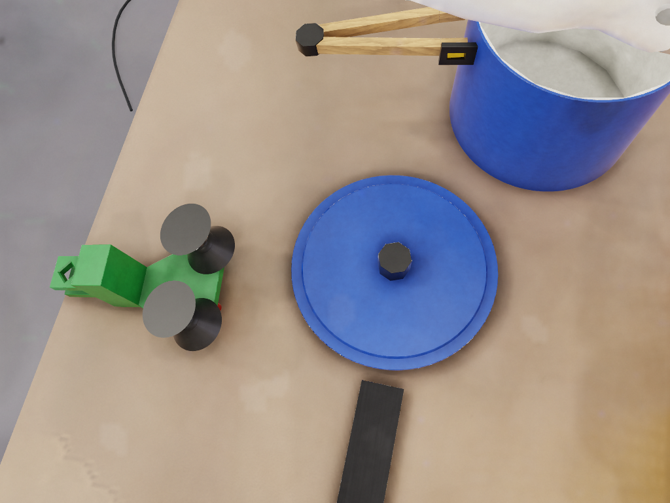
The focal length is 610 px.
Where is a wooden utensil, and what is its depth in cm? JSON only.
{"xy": [339, 44], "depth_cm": 45.2}
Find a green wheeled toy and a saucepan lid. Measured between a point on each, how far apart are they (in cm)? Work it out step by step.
Green wheeled toy: at (191, 238), depth ≈ 44.0 cm
Saucepan lid: at (417, 245), depth ≈ 48.5 cm
Offset in the image plane ≈ 16.8 cm
Depth offset = 48.5 - 44.0 = 4.5 cm
Total distance = √(offset in the image plane² + depth offset²) = √(16.8² + 4.5²) = 17.4 cm
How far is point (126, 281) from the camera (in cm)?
46.8
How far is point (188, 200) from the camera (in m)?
0.53
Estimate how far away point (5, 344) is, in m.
1.40
